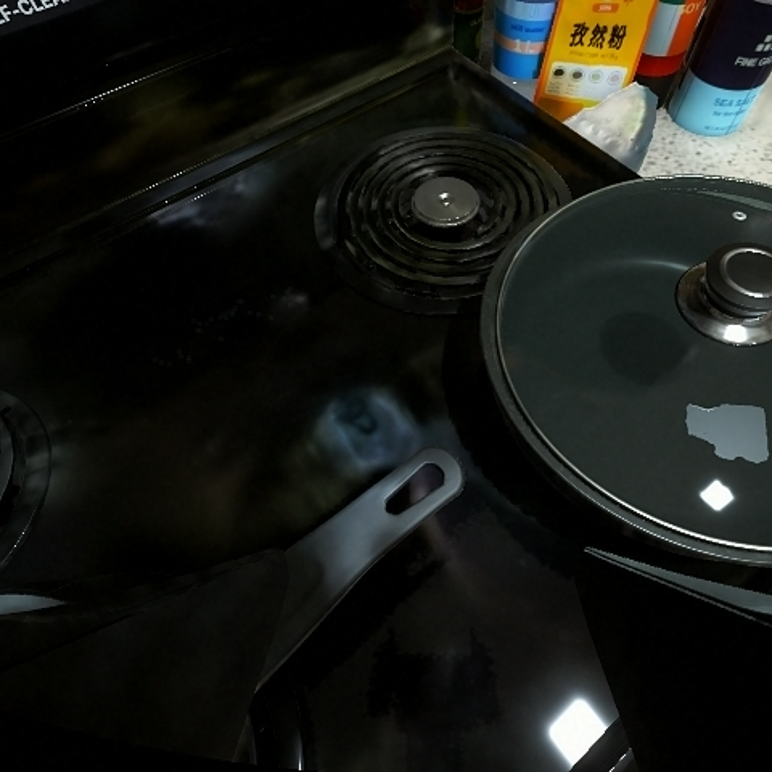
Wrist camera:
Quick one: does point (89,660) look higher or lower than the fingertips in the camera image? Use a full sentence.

Point (89,660) is lower in the camera image.

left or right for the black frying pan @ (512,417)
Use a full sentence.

In this image, the black frying pan @ (512,417) sits on the gripper's right.

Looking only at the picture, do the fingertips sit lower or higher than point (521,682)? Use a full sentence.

The fingertips are higher in the picture.

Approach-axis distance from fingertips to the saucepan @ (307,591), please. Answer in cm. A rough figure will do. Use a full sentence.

The gripper's remaining advance to be level with the saucepan @ (307,591) is 5 cm.

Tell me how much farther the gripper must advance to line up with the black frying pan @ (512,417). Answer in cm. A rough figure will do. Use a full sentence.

Measured along the approach axis, the fingertips are short of the black frying pan @ (512,417) by 14 cm.

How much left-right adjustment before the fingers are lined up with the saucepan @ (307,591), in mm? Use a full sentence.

The horizontal offset in the image from the tool tip to the saucepan @ (307,591) is 52 mm left.

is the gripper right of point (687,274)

No.

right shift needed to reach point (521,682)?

Yes.

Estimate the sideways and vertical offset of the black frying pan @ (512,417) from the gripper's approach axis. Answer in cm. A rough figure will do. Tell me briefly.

Shift 5 cm right and 5 cm down.

